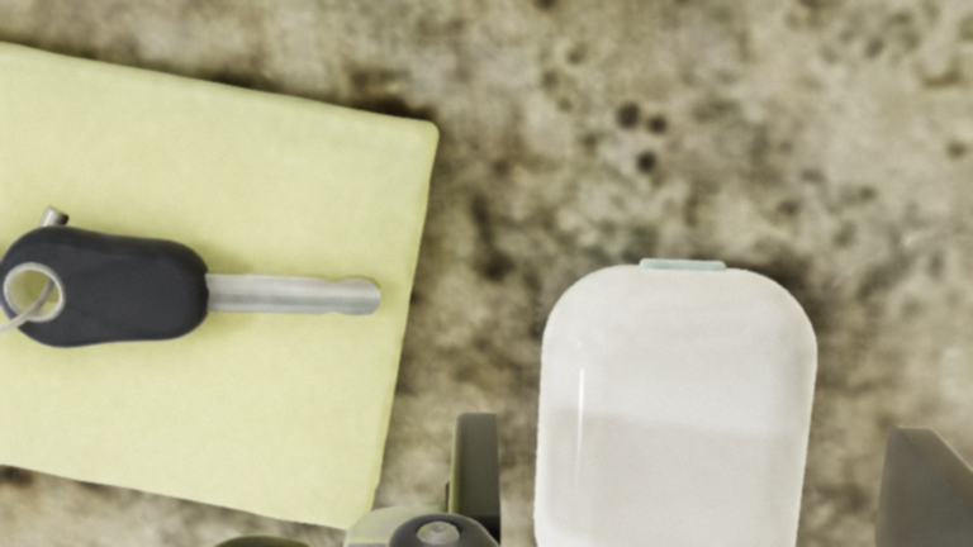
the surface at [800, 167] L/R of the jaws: Right
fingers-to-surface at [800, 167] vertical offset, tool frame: Up by 5 cm
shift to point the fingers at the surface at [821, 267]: Right by 3 cm; up by 3 cm
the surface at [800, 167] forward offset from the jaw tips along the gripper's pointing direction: 2 cm
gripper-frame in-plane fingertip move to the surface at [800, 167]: Right by 2 cm; up by 5 cm
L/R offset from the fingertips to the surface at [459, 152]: Left by 4 cm
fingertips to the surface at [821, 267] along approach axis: 2 cm
